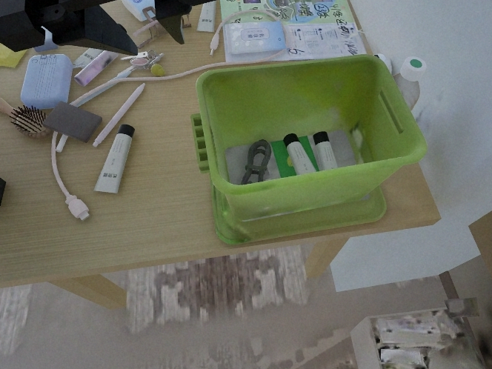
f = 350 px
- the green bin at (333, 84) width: 277 mm.
